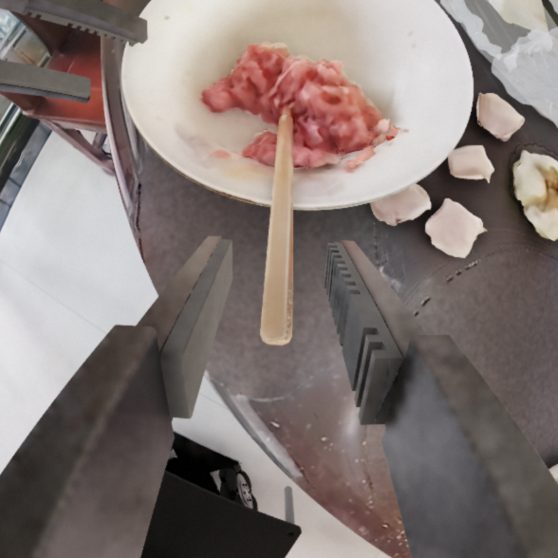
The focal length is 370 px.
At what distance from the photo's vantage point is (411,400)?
0.133 ft

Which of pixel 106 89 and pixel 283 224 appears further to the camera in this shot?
pixel 106 89

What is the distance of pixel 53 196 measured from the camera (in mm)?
958

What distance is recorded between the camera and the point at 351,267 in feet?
0.252

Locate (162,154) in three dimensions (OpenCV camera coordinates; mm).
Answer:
(-49, -54, 145)

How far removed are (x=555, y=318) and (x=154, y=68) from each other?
0.289m

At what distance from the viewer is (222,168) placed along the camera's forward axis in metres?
0.154

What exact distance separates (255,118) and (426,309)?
0.486 feet

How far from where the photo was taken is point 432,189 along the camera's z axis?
0.203 m

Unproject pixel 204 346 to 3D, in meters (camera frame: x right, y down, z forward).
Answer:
(-0.012, 0.011, 0.059)

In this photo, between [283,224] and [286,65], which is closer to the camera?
[283,224]

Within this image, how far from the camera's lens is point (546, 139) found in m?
0.207

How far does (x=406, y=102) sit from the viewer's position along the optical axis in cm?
17.8

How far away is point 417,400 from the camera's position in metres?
0.039

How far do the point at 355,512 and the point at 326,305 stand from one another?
0.135 metres

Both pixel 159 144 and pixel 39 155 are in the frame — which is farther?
pixel 39 155

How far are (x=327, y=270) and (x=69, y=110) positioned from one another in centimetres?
68.2
